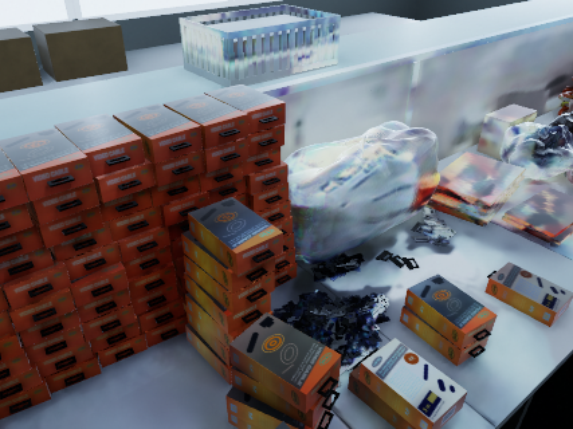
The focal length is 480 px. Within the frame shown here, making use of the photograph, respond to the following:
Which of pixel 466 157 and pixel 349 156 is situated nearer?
pixel 349 156

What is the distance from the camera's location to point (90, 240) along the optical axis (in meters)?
0.833

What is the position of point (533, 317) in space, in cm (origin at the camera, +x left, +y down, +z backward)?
(-57.0, 23.7, -111.8)

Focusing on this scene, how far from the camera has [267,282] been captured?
87.9 cm

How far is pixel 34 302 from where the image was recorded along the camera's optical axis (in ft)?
2.626

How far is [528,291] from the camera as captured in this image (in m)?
1.130

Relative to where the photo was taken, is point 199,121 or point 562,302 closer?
point 199,121

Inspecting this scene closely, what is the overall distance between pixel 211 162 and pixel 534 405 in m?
1.595

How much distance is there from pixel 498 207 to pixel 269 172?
846 mm

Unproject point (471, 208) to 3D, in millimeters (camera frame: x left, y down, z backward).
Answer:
(-557, -18, -1452)

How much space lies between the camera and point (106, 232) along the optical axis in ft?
2.791

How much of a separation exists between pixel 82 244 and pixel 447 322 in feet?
2.375

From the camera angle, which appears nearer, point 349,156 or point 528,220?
point 349,156

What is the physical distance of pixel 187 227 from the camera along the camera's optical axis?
3.178ft

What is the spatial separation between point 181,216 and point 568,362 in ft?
5.885

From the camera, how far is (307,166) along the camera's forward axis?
120.0 centimetres

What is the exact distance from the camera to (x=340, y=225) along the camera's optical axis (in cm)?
117.7
